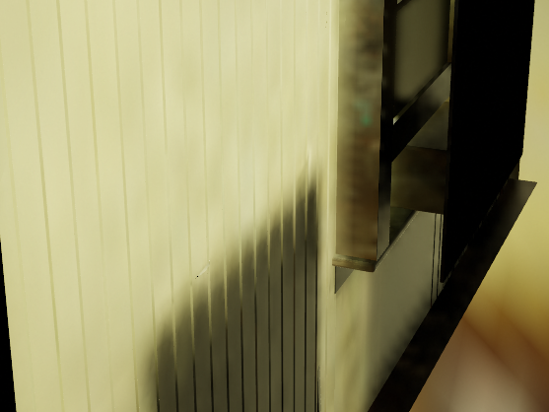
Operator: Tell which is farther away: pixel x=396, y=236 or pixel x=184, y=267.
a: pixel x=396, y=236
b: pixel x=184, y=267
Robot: a
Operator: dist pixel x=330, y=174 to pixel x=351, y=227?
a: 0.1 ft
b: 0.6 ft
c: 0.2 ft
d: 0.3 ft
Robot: b
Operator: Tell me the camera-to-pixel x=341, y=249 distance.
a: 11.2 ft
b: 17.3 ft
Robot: a
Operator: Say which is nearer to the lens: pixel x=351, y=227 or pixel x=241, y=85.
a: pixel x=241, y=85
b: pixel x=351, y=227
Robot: a
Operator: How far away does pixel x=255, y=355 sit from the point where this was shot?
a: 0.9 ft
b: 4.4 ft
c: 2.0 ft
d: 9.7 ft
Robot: d
